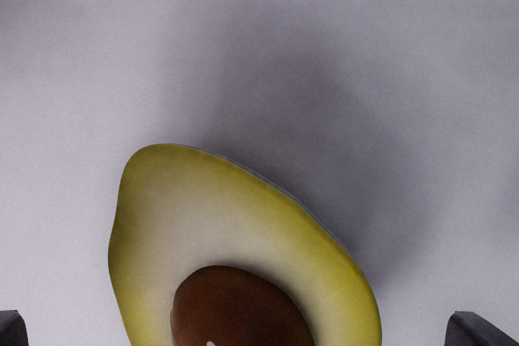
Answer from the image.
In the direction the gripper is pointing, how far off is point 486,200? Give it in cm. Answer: 3.3 centimetres
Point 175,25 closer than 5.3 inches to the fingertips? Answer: Yes
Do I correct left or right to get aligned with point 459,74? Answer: Right
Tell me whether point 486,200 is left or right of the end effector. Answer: Right
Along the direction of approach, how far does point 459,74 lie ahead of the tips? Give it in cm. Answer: 3.4 centimetres
